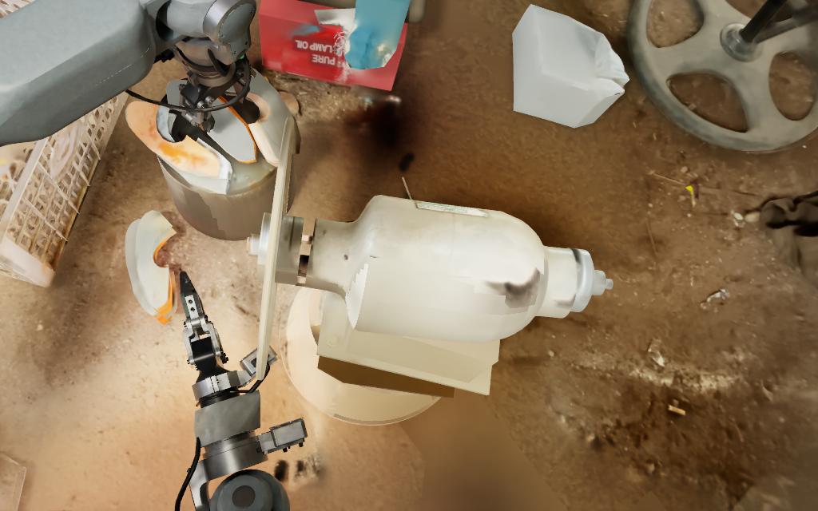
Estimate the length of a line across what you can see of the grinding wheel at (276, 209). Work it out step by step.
Real size ≈ 25.5 cm
Endpoints: (258, 379), (287, 117)
Apparent size = √((287 - 258)² + (379 - 117)²) = 264 px
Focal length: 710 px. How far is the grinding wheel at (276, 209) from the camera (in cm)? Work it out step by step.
Distance = focal length × real size / apparent size = 710 × 25.5 / 264 = 68.6 cm
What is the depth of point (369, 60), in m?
1.119
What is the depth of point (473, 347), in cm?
81.6
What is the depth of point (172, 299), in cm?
112.4
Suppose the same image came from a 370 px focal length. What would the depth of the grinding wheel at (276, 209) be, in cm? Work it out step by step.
Distance = focal length × real size / apparent size = 370 × 25.5 / 264 = 35.7 cm
